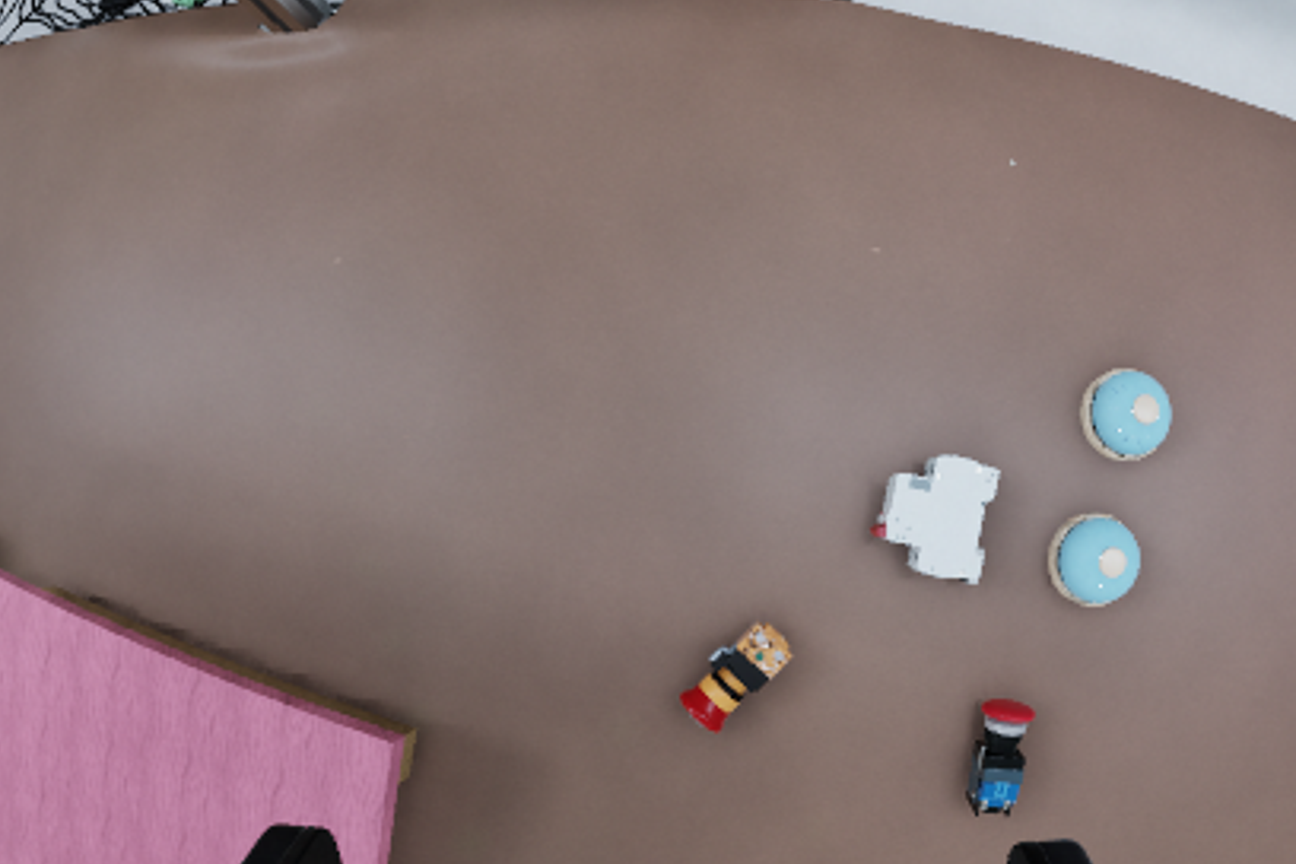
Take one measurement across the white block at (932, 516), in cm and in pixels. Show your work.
True size ≈ 7.5 cm
Endpoints: (921, 571), (946, 457)
Size in pixels = sqrt((946 - 921)^2 + (571 - 457)^2) = 117 px
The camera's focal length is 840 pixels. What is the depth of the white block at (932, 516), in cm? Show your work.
Depth = focal length * true size / size in pixels = 840 * 7.5 / 117 = 53.8 cm
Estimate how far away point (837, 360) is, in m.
0.57
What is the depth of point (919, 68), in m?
0.57
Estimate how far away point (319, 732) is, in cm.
49.3
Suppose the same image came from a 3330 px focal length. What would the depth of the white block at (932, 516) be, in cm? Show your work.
Depth = focal length * true size / size in pixels = 3330 * 7.5 / 117 = 213.5 cm
